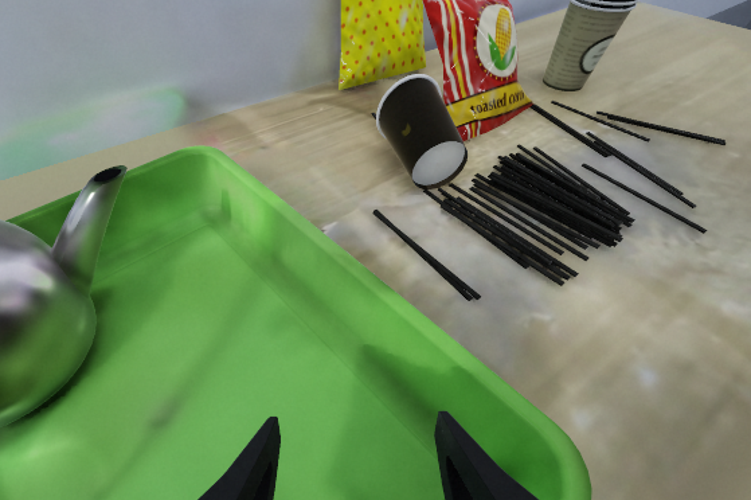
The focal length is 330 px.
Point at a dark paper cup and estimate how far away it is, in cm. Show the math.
Location: (410, 101)
Opposite edges: (396, 83), (446, 183)
Size in pixels = √((446 − 396)² + (183 − 83)²) = 112 px
Physical size ≈ 10.7 cm
Depth = focal length × physical size ÷ size in pixels = 330 × 10.7 ÷ 112 = 31.5 cm
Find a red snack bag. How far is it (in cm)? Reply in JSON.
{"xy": [473, 53], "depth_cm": 34.7}
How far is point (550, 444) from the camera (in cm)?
14.4
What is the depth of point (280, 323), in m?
0.24
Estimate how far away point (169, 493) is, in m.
0.18
